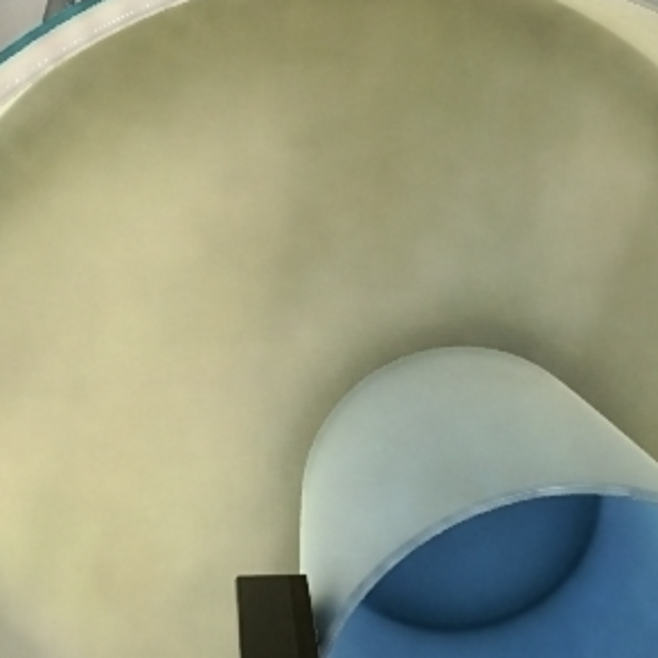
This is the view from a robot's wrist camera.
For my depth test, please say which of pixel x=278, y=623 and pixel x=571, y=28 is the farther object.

Pixel x=571, y=28.

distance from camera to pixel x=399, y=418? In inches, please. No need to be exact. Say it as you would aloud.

Seven inches.

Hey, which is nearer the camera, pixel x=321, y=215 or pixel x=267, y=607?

Pixel x=267, y=607.

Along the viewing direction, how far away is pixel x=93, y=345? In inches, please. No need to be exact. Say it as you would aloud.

Eight inches.

